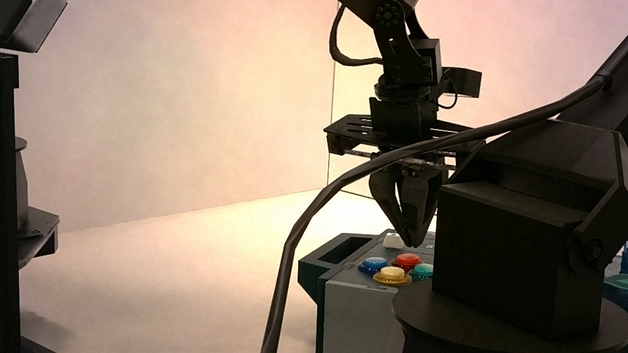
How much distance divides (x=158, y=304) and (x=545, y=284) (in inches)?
25.62

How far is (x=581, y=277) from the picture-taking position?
492 mm

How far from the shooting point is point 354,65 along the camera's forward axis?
1007 millimetres

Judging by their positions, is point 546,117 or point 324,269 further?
point 324,269

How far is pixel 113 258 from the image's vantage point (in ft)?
4.040

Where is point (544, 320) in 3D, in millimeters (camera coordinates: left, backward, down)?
(-110, -491, 69)

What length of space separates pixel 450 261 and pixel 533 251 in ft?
0.202

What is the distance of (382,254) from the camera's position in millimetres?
996

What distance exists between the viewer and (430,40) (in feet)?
2.921

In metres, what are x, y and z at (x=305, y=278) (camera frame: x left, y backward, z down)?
(0.008, -0.962, 0.095)

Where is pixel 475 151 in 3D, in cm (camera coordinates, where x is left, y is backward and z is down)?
(-8.8, -56.4, -1.4)

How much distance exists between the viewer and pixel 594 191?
0.499 m

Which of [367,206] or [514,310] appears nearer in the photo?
[514,310]

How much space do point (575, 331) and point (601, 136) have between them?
0.098 metres

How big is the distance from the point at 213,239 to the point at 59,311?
0.321m

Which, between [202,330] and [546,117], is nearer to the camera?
[546,117]

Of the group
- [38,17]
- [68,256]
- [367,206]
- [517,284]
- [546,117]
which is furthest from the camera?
[367,206]

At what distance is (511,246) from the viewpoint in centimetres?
50.6

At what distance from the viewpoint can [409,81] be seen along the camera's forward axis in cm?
87.3

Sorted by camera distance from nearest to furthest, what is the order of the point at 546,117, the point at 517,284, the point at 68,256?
the point at 517,284 < the point at 546,117 < the point at 68,256

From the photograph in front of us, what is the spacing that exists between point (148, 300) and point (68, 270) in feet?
0.474

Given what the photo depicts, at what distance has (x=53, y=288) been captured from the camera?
3.652 ft

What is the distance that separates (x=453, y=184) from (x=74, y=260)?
2.510 feet
